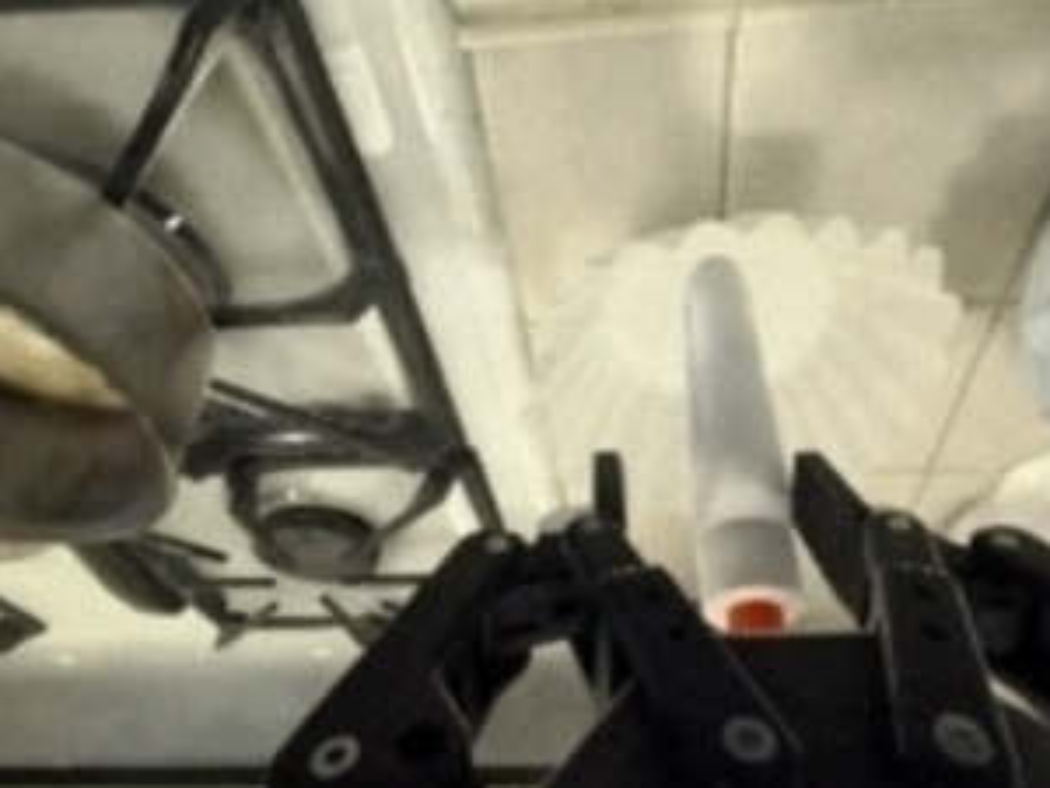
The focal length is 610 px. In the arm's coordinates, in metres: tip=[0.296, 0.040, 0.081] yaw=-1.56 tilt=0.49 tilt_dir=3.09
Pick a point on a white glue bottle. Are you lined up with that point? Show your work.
White glue bottle: pixel (726, 323)
Spot straight below the gripper: (684, 300)
Gap right in the picture ≈ 0.008 m
Gap up in the picture ≈ 0.022 m (measured in the arm's xy plane; from this camera angle, the point appears below the landing spot)
Picture right, in the arm's axes = (cos(yaw), sin(yaw)) = (cos(-1.56), sin(-1.56)) = (0.011, -1.000)
Picture up, in the arm's axes = (-sin(yaw), cos(yaw)) = (1.000, 0.011)
Move = gap right * picture right + gap up * picture up = 0.008 * (0.011, -1.000) + 0.022 * (1.000, 0.011) = (0.022, -0.008) m
Target = tip + move = (0.296, 0.040) + (0.022, -0.008) = (0.318, 0.032) m
Length of the move = sqrt(0.022^2 + (-0.008)^2) = 0.023 m
Lined up (within 0.02 m)? 0.023 >= 0.02, so no
